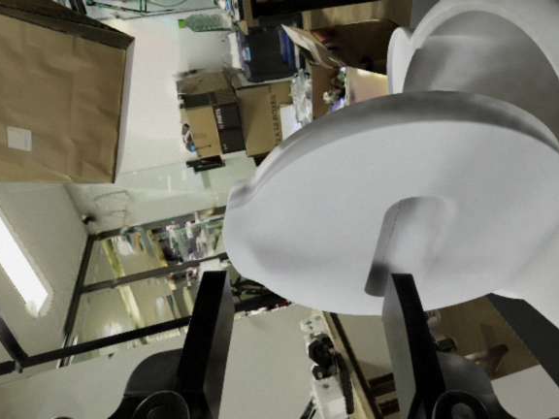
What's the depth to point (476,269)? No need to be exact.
Around 13 cm.
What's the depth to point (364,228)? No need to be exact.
Around 12 cm.
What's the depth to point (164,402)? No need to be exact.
Around 9 cm.
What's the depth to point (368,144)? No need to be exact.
Around 9 cm.
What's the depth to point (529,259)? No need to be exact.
Around 13 cm.
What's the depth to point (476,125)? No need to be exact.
Around 9 cm.
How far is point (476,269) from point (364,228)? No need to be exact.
My estimate is 5 cm.
